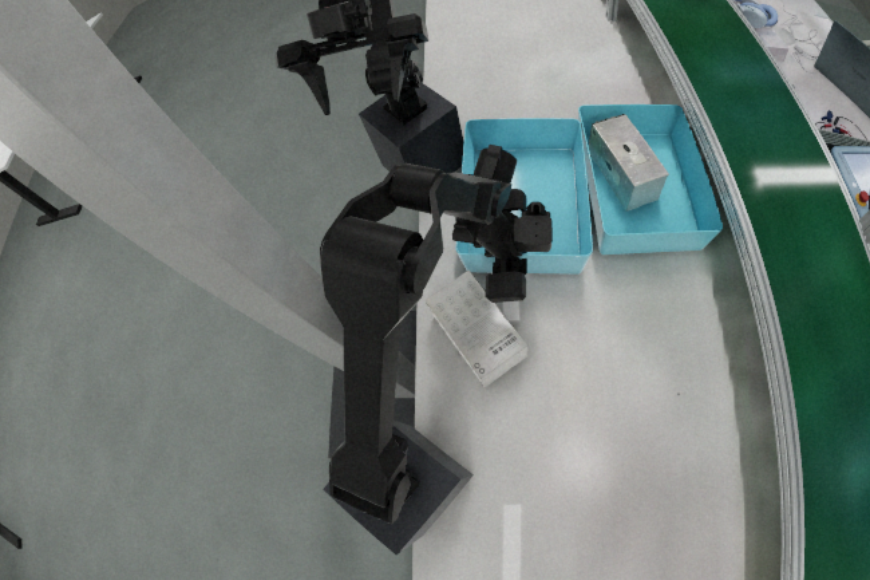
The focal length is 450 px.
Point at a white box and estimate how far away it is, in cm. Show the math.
Position in the image: (485, 347)
Endpoints: (448, 285), (508, 369)
Span in the image = sqrt((508 - 448)^2 + (369 - 285)^2) = 103 px
True span ≈ 17.6 cm
Distance from the camera = focal length * true span / span in the image = 450 * 17.6 / 103 = 76.9 cm
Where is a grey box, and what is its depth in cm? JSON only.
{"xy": [609, 135], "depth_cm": 80.7}
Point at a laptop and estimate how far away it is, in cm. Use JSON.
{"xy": [846, 52], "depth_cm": 83.1}
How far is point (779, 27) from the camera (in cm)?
109.6
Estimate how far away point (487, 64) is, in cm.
107.3
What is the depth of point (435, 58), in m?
1.120
